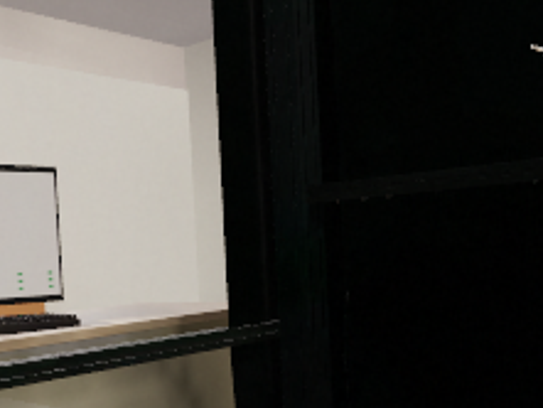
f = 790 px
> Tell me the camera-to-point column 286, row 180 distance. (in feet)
5.8 feet
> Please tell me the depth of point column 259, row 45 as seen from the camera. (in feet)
6.1 feet
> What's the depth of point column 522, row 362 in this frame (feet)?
6.2 feet
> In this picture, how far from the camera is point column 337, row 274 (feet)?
6.7 feet
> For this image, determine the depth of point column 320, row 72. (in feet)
6.9 feet
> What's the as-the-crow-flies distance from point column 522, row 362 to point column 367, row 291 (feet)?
1.3 feet
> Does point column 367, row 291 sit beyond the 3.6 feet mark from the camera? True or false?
True
